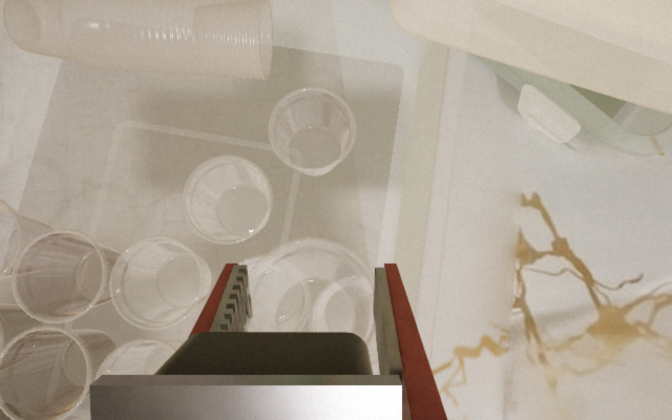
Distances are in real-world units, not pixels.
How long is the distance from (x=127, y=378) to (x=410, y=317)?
3.24 inches

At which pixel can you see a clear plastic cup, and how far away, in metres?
[240, 209], 0.245 metres

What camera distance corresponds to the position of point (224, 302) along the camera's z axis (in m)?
0.11

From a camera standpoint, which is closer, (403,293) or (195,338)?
(195,338)

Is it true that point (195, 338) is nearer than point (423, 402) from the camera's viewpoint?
Yes

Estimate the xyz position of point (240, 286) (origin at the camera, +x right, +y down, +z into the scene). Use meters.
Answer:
(-0.028, 0.022, 0.122)

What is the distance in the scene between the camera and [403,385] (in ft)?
0.31

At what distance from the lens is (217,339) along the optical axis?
2.01 inches

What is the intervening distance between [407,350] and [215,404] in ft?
0.23

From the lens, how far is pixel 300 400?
0.119ft

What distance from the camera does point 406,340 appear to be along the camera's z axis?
102 millimetres

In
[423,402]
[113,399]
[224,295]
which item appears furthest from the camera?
[224,295]

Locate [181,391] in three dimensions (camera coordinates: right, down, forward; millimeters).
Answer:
(-13, 16, 36)

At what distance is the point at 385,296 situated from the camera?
0.387ft

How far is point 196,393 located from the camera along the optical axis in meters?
0.04

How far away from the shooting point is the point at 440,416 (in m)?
0.08
